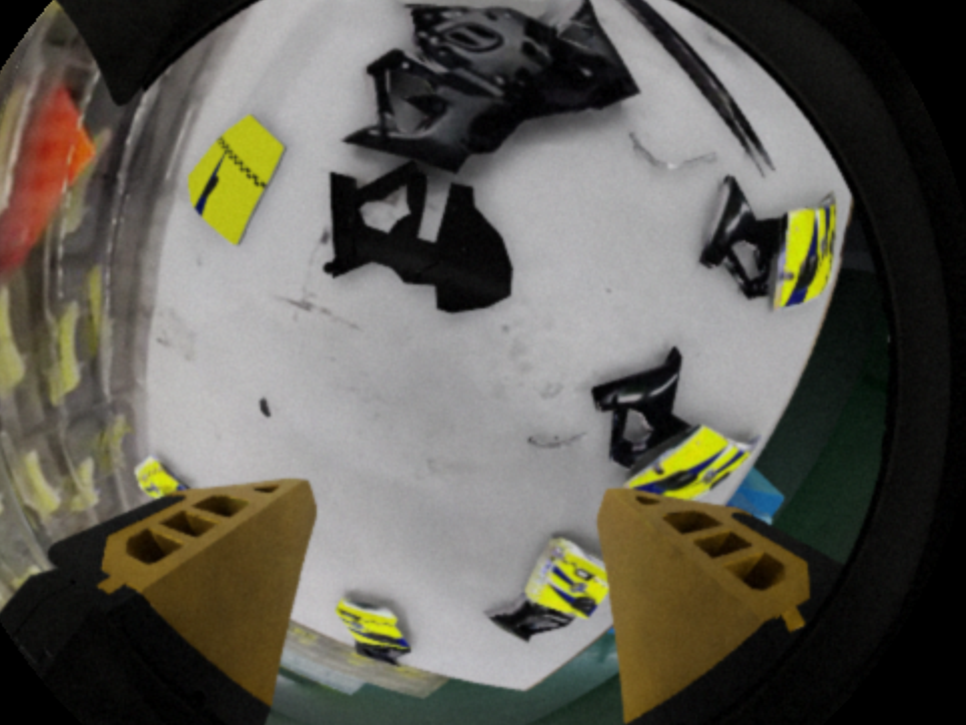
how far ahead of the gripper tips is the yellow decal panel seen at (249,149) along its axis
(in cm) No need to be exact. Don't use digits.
Seven centimetres
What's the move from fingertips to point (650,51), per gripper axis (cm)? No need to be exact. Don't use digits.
Right eight centimetres; up fifteen centimetres; forward eight centimetres
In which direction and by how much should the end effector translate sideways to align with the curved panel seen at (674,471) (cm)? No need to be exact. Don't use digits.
Right ten centimetres
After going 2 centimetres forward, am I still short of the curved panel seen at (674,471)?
Yes
